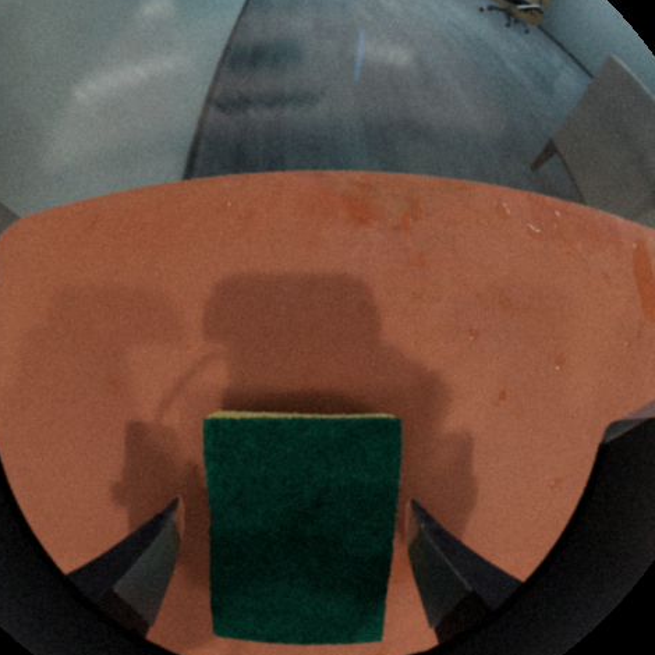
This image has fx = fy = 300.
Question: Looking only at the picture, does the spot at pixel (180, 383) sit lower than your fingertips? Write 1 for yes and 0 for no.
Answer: 0.

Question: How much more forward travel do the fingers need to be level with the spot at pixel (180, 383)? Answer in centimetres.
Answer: 4.0 centimetres or so.

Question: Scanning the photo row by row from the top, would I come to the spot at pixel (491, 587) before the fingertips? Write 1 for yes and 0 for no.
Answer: 0.

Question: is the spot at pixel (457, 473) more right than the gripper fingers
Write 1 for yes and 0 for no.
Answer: 1

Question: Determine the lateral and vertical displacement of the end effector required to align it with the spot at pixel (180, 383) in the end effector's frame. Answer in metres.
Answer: Shift 0.052 metres to the left and 0.038 metres up.

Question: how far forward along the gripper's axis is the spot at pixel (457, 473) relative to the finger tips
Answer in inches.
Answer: Around 0.7 inches to go.

